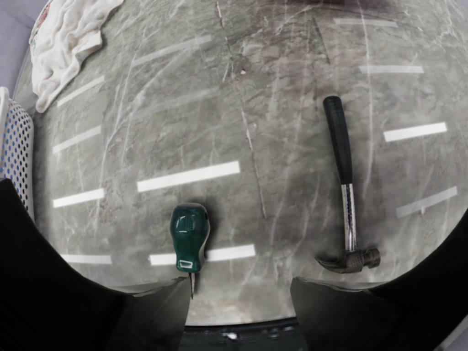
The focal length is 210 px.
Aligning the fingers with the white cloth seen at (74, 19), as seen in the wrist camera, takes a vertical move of 9.9 in up.
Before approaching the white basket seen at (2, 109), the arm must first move 13.1 in to the left and 4.7 in up.
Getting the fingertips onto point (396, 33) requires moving 8.6 in to the right, 8.1 in up and 6.4 in forward.
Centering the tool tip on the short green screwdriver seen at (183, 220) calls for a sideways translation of 1.7 in to the left.
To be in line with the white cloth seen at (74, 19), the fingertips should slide 10.4 in to the left.
